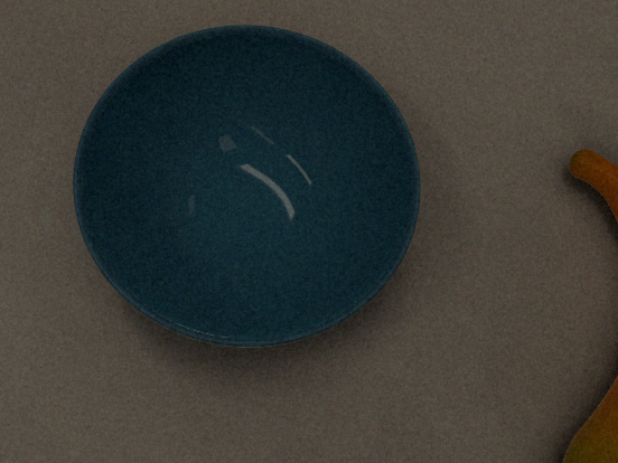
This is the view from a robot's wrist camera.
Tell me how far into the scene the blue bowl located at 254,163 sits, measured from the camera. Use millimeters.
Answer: 352 mm
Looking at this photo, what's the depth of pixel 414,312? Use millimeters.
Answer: 345 mm
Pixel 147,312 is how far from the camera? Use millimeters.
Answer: 266 mm
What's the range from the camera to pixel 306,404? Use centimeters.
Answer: 32.6 cm
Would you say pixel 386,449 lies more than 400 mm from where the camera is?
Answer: No
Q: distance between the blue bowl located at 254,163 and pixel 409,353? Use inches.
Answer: 4.9 in
